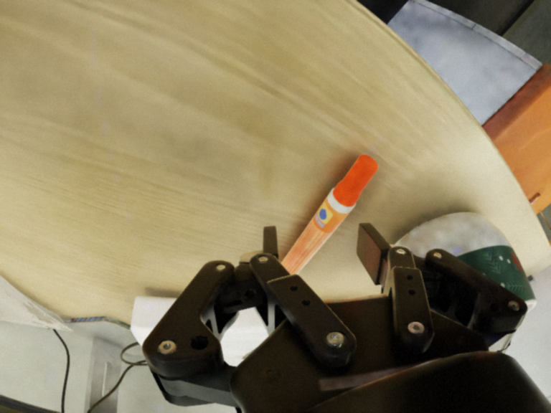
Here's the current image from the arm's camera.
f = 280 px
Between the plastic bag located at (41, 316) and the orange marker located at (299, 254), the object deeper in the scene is the plastic bag.
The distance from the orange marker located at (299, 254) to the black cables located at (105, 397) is 461 millimeters.
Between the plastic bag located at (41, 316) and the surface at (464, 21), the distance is 963 millimeters.
